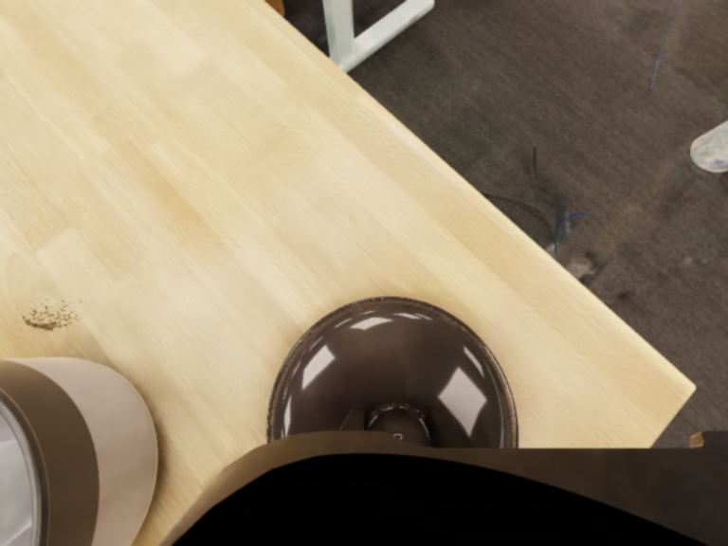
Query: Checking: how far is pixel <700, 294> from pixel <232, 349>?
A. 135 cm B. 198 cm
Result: A
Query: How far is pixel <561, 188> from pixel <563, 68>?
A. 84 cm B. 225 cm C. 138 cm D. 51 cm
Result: D
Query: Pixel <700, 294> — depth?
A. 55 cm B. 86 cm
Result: B
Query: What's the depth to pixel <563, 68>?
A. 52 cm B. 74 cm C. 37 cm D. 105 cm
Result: D
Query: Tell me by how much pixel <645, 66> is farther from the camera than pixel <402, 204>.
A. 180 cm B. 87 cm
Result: B
